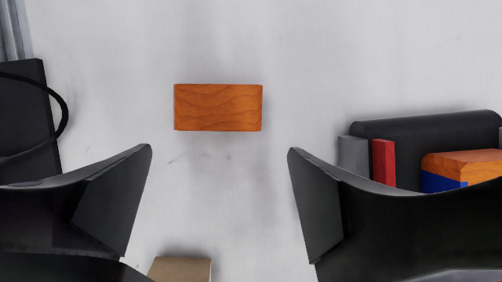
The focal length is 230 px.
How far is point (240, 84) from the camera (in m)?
0.16
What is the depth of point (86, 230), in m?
0.08
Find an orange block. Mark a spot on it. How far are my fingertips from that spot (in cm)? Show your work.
Where the fingertips would meet: pixel (219, 143), depth: about 14.5 cm
Orange block: pixel (223, 105), depth: about 15.7 cm
Ahead = object depth - fingertip depth = 15.7 - 14.5 = 1.2 cm
Right of the fingertips: about 0.2 cm
Down from the fingertips: about -2.5 cm
Distance = sqrt(ahead^2 + right^2 + down^2) = sqrt(1.2^2 + 0.2^2 + (-2.5)^2) = 2.8 cm
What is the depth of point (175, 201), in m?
0.23
